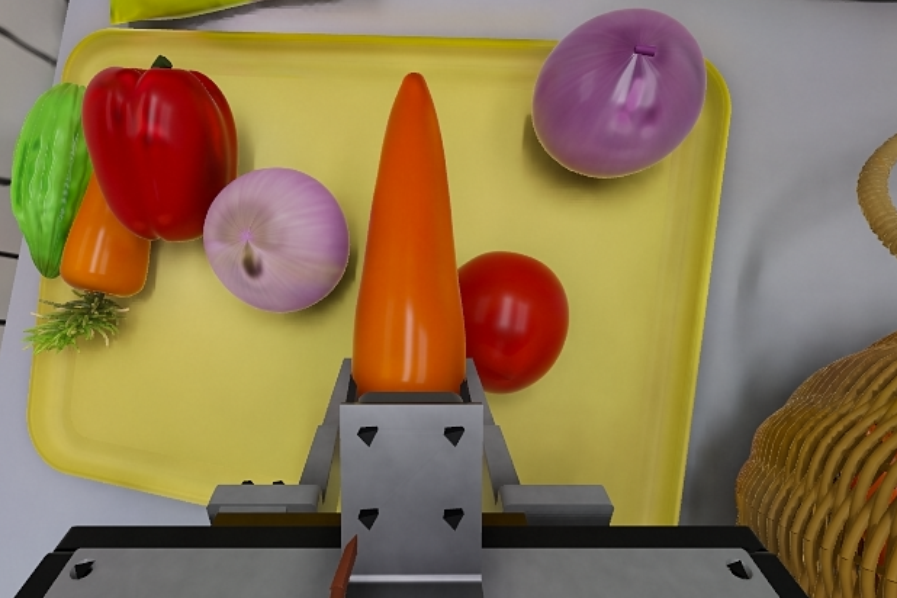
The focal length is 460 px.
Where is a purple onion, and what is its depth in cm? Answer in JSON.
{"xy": [261, 230], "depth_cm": 23.3}
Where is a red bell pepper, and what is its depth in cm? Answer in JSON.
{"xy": [157, 192], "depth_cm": 24.7}
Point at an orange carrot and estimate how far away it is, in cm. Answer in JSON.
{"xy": [415, 279], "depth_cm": 17.1}
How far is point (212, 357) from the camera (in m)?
0.308
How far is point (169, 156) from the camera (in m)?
0.241
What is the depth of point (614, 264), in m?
0.263
